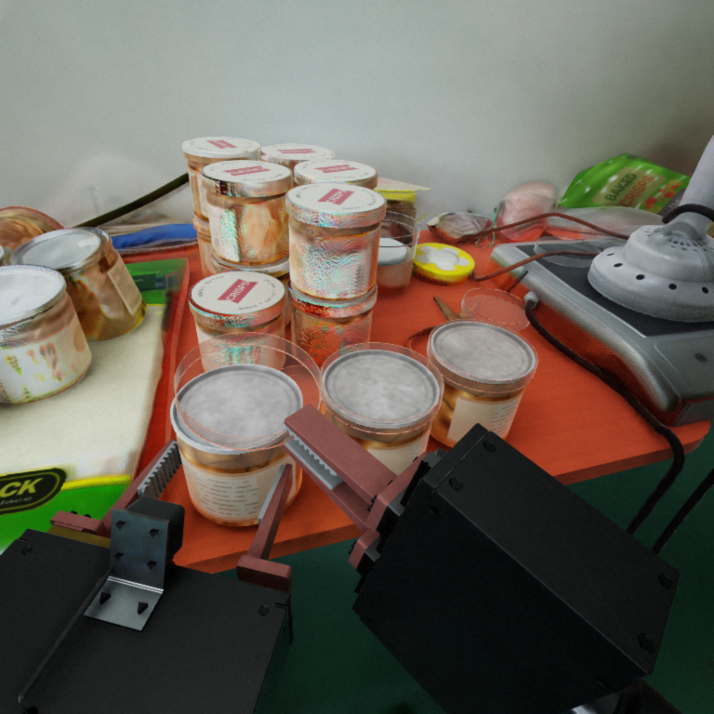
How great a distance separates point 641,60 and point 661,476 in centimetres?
112.3

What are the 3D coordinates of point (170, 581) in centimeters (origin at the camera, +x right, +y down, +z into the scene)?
(-8.7, 10.4, 20.8)

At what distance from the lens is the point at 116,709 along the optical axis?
0.551ft

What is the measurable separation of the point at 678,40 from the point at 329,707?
4.380ft

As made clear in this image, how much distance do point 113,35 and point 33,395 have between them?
474 millimetres

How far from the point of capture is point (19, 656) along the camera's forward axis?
0.589 ft

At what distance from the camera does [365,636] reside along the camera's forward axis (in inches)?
36.61

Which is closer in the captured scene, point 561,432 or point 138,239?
point 561,432

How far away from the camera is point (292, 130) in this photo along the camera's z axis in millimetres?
673

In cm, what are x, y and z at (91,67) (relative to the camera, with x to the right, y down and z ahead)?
(-33.4, -36.5, 56.4)

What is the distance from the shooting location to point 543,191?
32.13 inches

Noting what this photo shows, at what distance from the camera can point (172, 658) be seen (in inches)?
7.20

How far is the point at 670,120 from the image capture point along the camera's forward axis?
855mm

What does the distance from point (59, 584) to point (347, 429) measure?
16.9cm

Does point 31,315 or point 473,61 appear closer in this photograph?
point 31,315

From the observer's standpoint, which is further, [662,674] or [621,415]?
[662,674]

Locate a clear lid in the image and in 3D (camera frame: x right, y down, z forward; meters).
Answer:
[395, 374], at (0.027, 0.012, 0.318)

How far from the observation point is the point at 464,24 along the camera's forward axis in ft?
2.16
